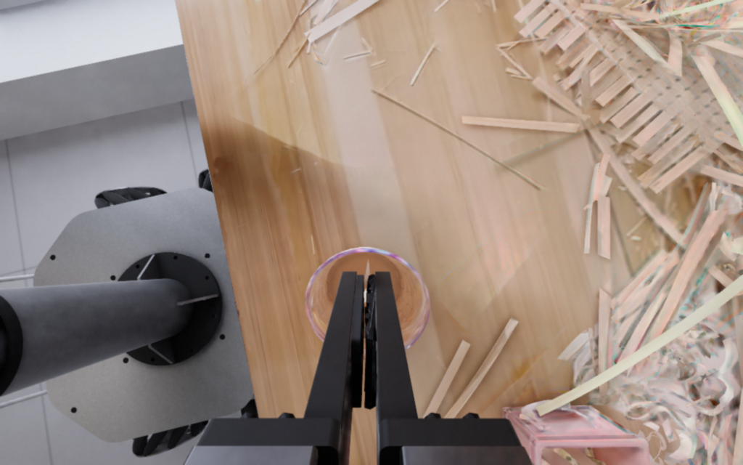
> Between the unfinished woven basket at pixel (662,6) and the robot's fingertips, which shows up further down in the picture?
In the picture, the robot's fingertips appear further down.
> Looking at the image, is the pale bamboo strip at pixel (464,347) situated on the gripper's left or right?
Right, judging by the image.
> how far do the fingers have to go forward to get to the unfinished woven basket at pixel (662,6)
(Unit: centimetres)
25.3 cm forward.
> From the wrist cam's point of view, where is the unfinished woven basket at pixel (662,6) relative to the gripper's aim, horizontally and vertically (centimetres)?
Just 29.5 cm to the right and 18.6 cm up.
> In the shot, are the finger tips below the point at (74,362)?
No.
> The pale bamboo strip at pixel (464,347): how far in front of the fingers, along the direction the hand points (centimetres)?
Around 13.8 cm forward.
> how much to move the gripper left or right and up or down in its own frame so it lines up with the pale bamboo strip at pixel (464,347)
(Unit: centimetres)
Aligning the claw with the pale bamboo strip at pixel (464,347) in the gripper's frame takes 9.3 cm to the right and 13.3 cm down.
